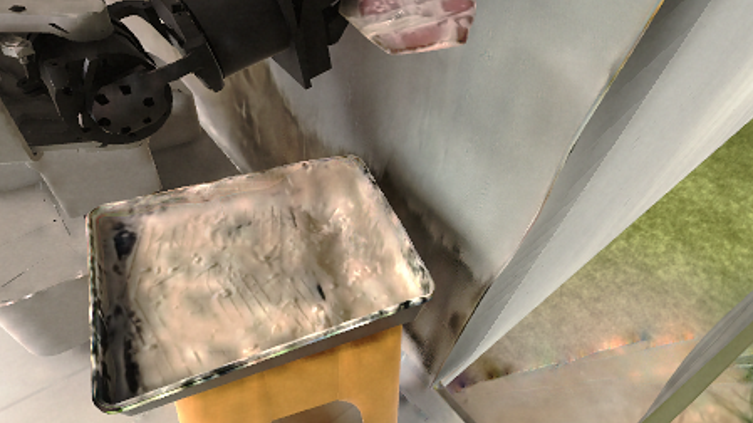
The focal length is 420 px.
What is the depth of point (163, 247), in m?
0.524
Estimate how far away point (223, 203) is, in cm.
58.2
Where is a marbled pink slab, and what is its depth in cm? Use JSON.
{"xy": [415, 20], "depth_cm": 29.9}
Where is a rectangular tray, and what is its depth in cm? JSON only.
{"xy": [354, 331], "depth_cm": 48.3}
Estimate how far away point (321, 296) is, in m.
0.535
